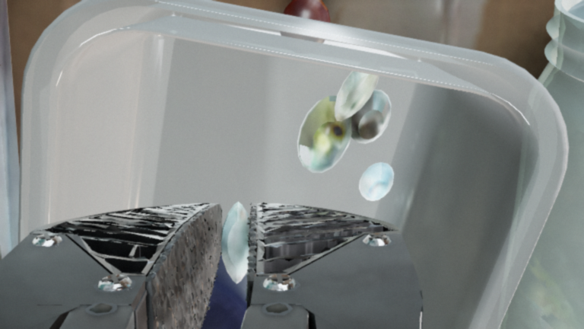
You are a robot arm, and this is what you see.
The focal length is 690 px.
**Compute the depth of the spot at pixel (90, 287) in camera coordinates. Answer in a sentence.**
The spot at pixel (90, 287) sits about 96 mm away.

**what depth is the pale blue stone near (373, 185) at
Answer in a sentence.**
I'd estimate 203 mm.

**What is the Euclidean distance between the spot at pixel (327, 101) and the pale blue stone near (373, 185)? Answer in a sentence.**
That's roughly 29 mm.

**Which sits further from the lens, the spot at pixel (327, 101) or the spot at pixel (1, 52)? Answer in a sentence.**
The more distant is the spot at pixel (327, 101).

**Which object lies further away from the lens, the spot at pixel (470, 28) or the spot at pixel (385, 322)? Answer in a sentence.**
The spot at pixel (470, 28) is more distant.

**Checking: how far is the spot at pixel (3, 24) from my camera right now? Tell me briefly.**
Roughly 149 mm.

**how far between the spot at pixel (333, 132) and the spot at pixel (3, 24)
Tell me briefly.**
Best guess: 89 mm.

